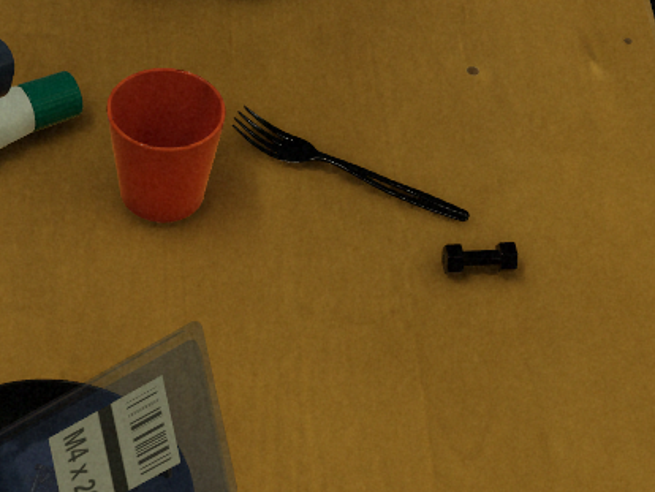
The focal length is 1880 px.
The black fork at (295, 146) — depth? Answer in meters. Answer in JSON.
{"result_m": 1.34}
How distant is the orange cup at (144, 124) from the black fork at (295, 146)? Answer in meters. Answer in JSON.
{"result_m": 0.11}
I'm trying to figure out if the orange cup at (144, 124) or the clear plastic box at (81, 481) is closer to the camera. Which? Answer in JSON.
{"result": "clear plastic box"}
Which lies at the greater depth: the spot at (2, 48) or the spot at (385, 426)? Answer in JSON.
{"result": "spot at (385, 426)"}
